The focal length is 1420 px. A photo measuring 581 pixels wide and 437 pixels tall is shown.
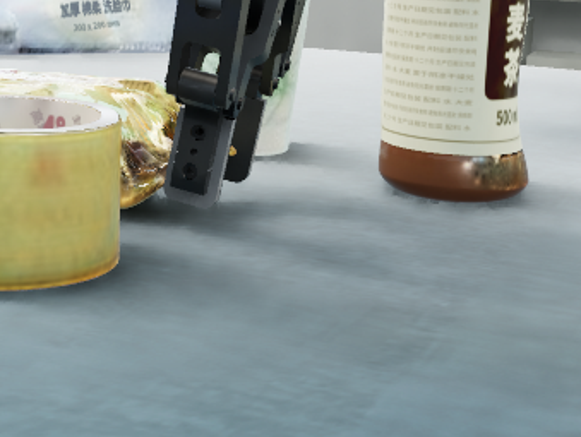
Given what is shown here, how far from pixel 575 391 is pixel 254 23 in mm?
213

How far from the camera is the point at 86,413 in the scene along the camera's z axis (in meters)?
0.361

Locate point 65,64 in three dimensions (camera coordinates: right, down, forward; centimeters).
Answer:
(-17.2, -11.8, 107.6)

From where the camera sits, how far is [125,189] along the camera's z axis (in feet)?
1.875

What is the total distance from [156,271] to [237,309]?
0.165 feet

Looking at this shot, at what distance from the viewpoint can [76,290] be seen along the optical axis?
470 mm

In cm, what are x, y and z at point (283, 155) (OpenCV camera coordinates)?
(-0.4, -3.3, 74.0)

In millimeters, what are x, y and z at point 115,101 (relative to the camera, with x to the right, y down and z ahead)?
(-72, -48, 584)

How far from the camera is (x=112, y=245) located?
0.492m

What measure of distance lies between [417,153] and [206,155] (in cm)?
12.5

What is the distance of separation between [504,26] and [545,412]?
277mm

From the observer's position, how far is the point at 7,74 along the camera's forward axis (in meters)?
0.594

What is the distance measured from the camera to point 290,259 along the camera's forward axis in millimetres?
527

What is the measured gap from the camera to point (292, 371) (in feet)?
1.326

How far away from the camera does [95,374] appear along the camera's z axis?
1.280 ft

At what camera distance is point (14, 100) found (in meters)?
0.529

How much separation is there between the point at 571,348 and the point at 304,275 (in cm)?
10.5
